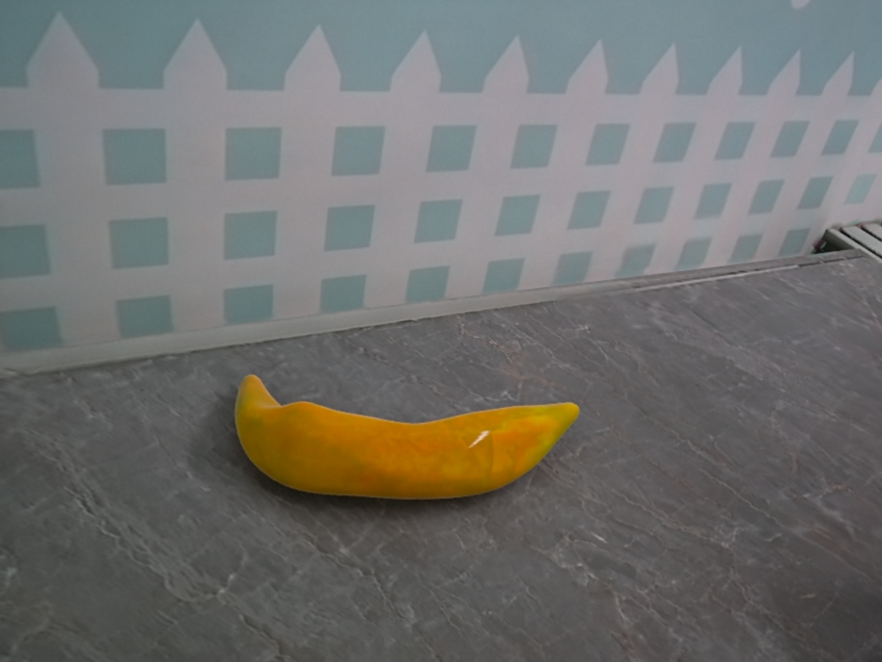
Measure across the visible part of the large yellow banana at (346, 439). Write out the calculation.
True size ≈ 14.5 cm
Edges: (237, 430), (543, 457)
Size in pixels = √((543 − 237)² + (457 − 430)²) = 307 px
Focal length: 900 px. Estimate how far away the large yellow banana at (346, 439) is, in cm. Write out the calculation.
Distance = focal length × true size / size in pixels = 900 × 14.5 / 307 = 42.5 cm
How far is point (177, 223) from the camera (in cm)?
48.9
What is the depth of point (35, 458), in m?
0.398
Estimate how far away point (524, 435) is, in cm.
43.2
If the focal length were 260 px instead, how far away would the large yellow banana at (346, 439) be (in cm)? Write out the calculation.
Distance = focal length × true size / size in pixels = 260 × 14.5 / 307 = 12.3 cm
